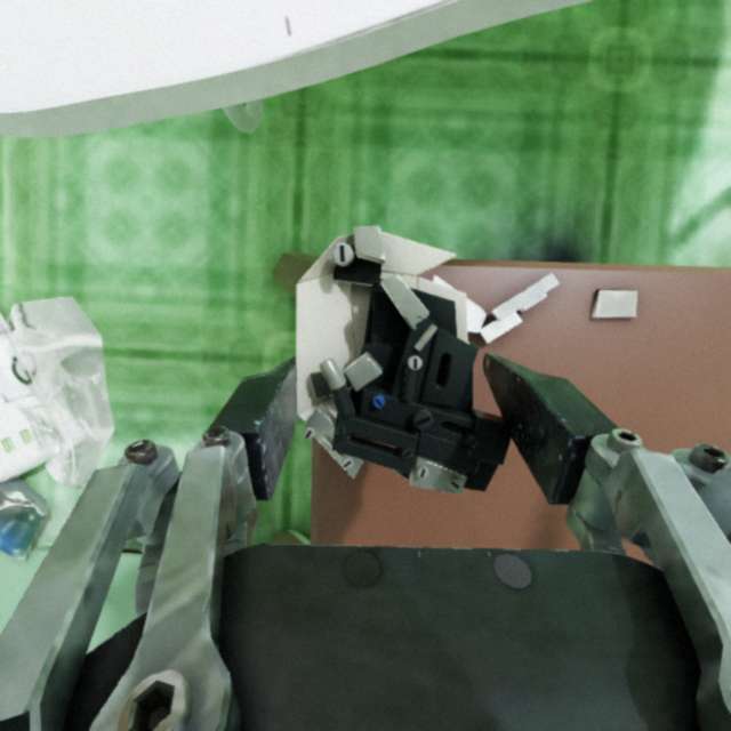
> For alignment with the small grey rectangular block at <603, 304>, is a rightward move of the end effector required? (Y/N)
Y
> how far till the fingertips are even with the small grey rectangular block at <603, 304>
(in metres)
roughly 0.065m
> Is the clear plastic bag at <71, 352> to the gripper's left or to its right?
left
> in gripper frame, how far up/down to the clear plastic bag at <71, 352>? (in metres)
down 0.080m
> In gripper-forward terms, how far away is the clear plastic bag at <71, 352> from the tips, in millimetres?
roughly 179mm
